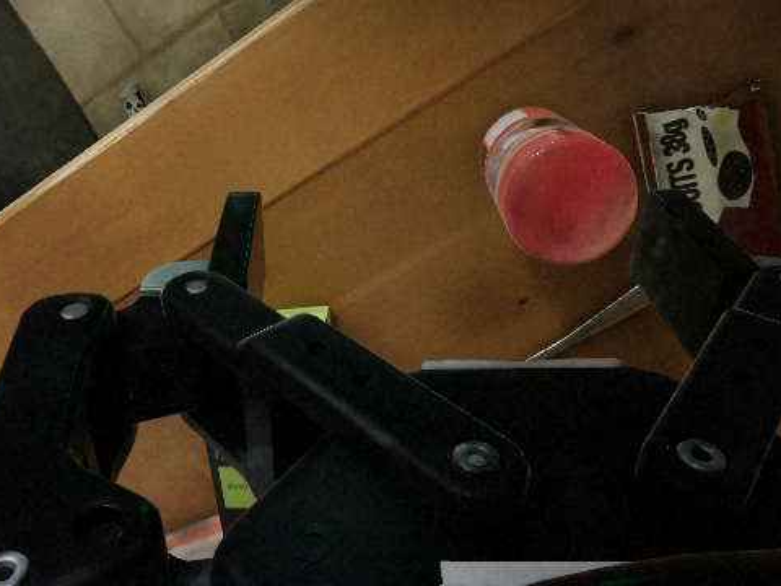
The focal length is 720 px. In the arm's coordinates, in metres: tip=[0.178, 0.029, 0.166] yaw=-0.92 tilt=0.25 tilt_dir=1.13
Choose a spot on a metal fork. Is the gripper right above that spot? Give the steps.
Metal fork: pixel (625, 303)
Where the gripper would land: (425, 107)
Error right in the picture: about 0.124 m
Error up in the picture: about -0.112 m
Picture right, in the arm's axes = (cos(yaw), sin(yaw)) = (cos(-0.92), sin(-0.92)) = (0.606, -0.796)
Picture up, in the arm's axes = (-sin(yaw), cos(yaw)) = (0.796, 0.606)
Move = error right * picture right + error up * picture up = 0.124 * (0.606, -0.796) + (-0.112) * (0.796, 0.606) = (-0.014, -0.167) m
Goal = tip + move = (0.178, 0.029) + (-0.014, -0.167) = (0.164, -0.138) m
Distance to move = sqrt((-0.014)^2 + (-0.167)^2) = 0.168 m
Lined up (within 0.02 m)? 0.168 >= 0.02, so no
